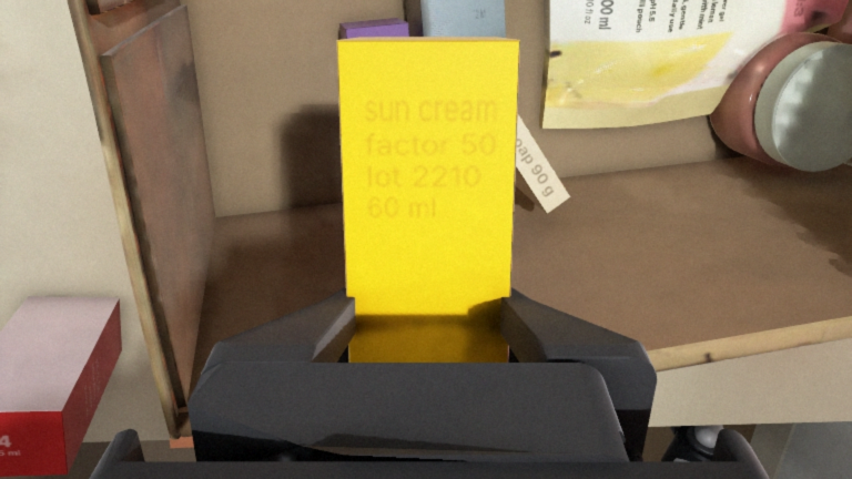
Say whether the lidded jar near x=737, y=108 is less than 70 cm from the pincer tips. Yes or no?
yes
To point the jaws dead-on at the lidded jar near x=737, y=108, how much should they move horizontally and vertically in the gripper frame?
21.6 cm to the right, 3.2 cm down
